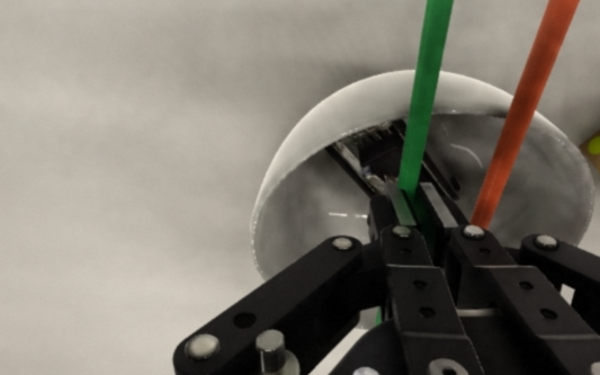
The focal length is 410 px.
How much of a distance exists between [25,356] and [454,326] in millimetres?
509

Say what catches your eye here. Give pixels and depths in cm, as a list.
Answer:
- green straw (436,29): 11.2 cm

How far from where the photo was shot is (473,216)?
0.17 metres

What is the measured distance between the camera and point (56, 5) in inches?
7.76

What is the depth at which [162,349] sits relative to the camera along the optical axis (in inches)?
17.24

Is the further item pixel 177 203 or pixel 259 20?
pixel 177 203

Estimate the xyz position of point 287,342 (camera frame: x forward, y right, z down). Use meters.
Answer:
(0.096, -0.003, 0.035)

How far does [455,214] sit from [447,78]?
56 mm

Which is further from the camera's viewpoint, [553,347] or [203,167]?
[203,167]

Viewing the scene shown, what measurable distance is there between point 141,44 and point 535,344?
0.21 m

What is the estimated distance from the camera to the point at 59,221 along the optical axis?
30.2 centimetres

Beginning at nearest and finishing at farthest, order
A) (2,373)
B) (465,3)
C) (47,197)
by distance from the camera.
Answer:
(465,3)
(47,197)
(2,373)

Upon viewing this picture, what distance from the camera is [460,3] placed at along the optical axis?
19.3cm

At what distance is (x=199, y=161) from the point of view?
26.3 cm

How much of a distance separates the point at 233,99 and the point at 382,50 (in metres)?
0.09

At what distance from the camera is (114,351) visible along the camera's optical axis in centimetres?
44.1

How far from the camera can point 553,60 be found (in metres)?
0.12

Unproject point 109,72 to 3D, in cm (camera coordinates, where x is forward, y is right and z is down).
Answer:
(22.1, -10.1, -6.1)
